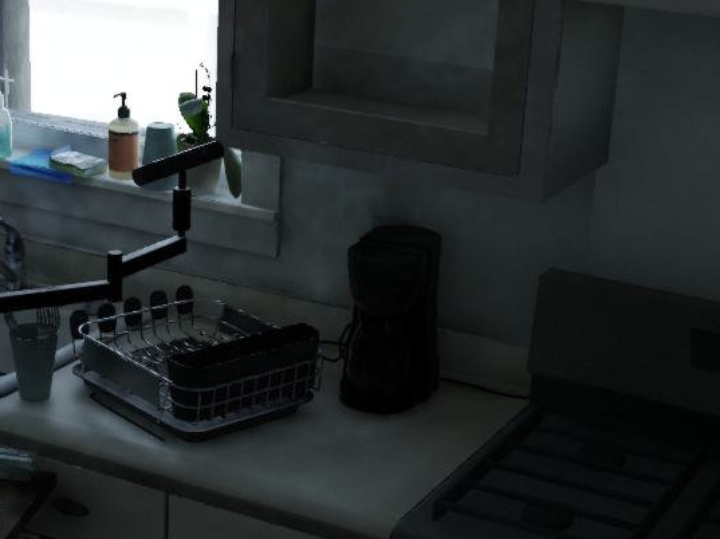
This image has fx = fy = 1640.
Input: Please report the distance between the lens and the coffee maker at (x=378, y=259). [meters] Number only.
Output: 2.91
Input: Please report the distance between the lens and the cutlery caddy at (x=268, y=358). [meters] Number only.
Output: 2.84
Input: Please report the distance between the lens and the dish rack at (x=105, y=360). [meters] Number only.
Output: 2.91
